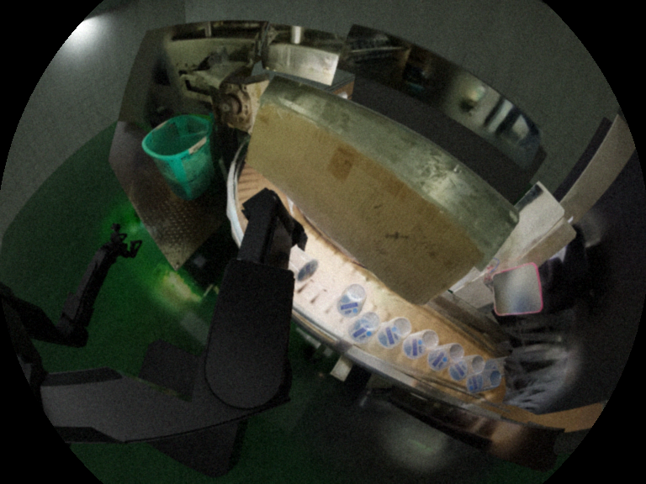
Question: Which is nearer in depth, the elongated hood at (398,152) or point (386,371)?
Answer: elongated hood at (398,152)

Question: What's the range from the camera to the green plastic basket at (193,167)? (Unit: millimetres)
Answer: 909

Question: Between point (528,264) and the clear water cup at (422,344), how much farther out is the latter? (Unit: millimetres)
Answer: 118

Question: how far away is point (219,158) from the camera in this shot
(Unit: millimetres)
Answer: 1168

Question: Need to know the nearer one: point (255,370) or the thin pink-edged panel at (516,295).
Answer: point (255,370)

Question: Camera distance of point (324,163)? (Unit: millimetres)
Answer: 427

